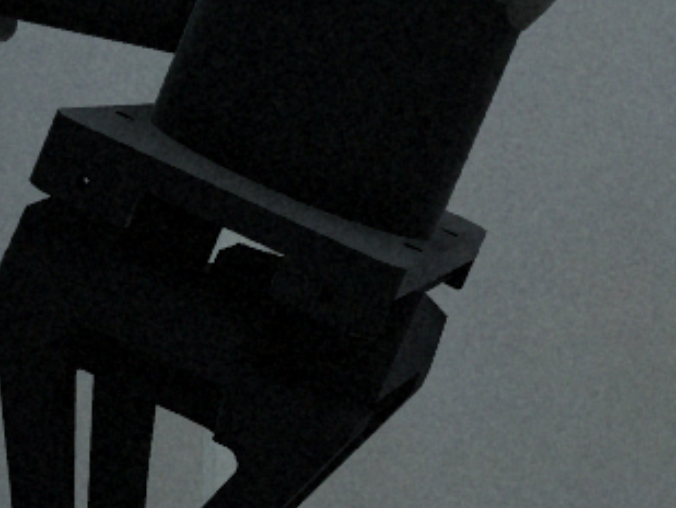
Give the depth of point [222, 362] relative to the camera.
(A) 67.3 centimeters
(B) 25.7 centimeters
(C) 15.9 centimeters
(D) 41.6 centimeters
D
Tell me the distance between point [101, 485] and point [18, 294].
(A) 4.9 centimeters
(B) 7.6 centimeters
(C) 3.2 centimeters
B
What's the distance to point [18, 294] from the camera position?
(A) 89.9 centimeters
(B) 19.9 centimeters
(C) 42.3 centimeters
C
